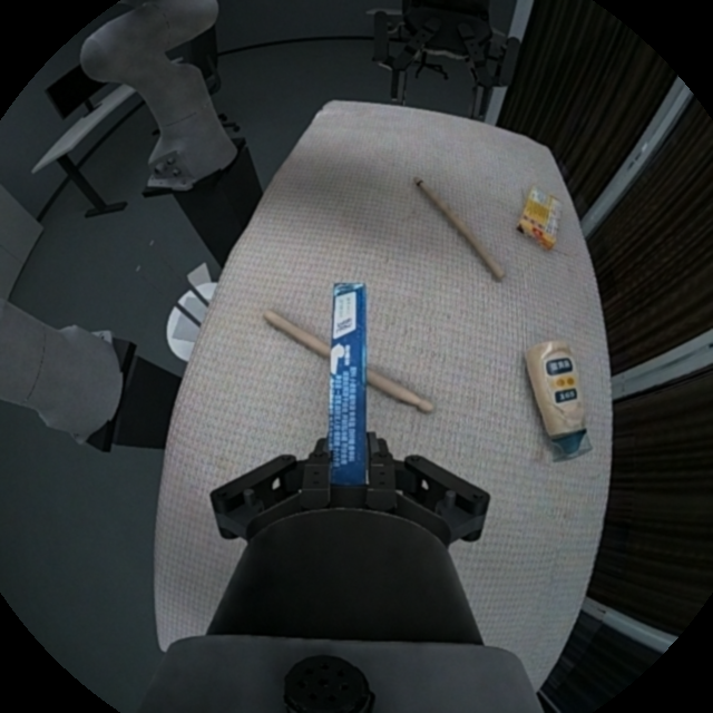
Of the mayonnaise bottle at pixel (562, 401) and the yellow food packet at pixel (543, 212), the lower depth value goes to the mayonnaise bottle.
Looking at the surface at (559, 334) and the surface at (514, 549), the one further back is the surface at (559, 334).
The camera depth at the surface at (172, 574) is 26.2 centimeters.
Of the pair the surface at (477, 169) and the plain wooden drumstick at pixel (321, 347), the one farther out is the surface at (477, 169).
Between the surface at (545, 124) and the surface at (306, 378), the one lying at greater depth is the surface at (545, 124).
A straight line from the surface at (559, 334) to the plain wooden drumstick at pixel (321, 347) would be 33.9 centimeters long.
